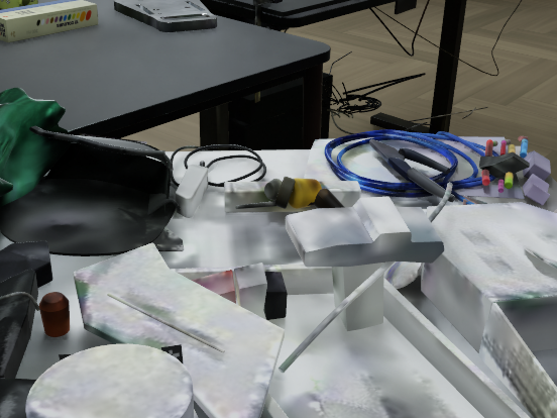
Prompt: Say whether the silver metal plate at (x=188, y=10) sits closer to the lens than the pliers at (x=396, y=160) does. Yes or no?
Response: No

Prompt: Say whether pixel (x=378, y=177) sits closer to the lens than pixel (x=182, y=243) does. Yes or no?
Response: No

Prompt: Say whether pixel (x=284, y=44) sits closer to the lens than pixel (x=258, y=141) does. Yes or no?
Response: Yes

Prompt: Say whether pixel (x=326, y=186) sits closer to the lens than pixel (x=158, y=23) does. Yes or no?
Response: Yes

Prompt: dist the pliers at (x=396, y=160) to pixel (x=258, y=141)? Answer in a sentence.
Response: The segment joining the pliers at (x=396, y=160) and pixel (x=258, y=141) has a length of 1.16 m.

Prompt: Camera distance of pixel (x=395, y=118)? Answer in a sentence.
Response: The camera's distance to pixel (x=395, y=118) comes out to 3.20 m.

